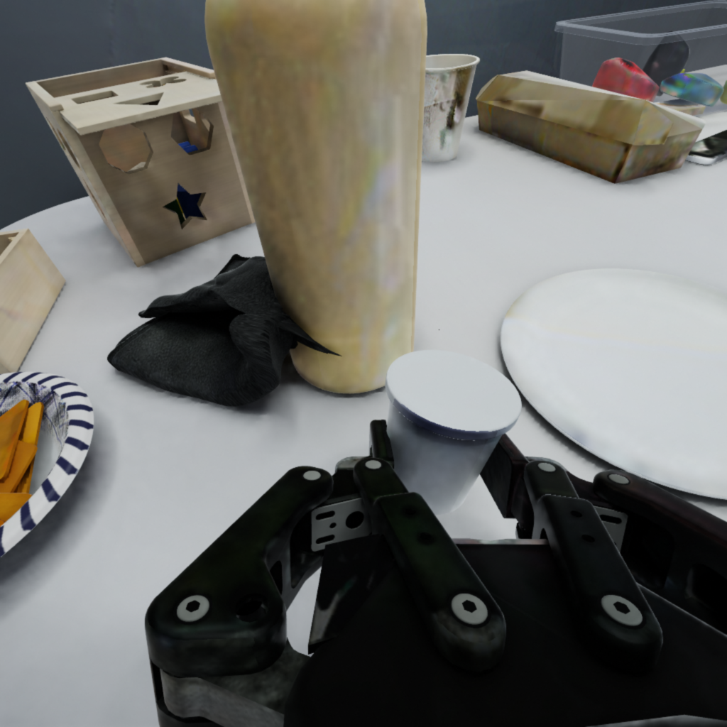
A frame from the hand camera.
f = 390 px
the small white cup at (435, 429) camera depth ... 12 cm
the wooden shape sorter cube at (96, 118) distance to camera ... 28 cm
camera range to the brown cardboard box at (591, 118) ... 46 cm
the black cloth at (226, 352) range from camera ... 26 cm
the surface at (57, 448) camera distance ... 24 cm
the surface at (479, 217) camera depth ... 43 cm
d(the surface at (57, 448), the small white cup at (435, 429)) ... 24 cm
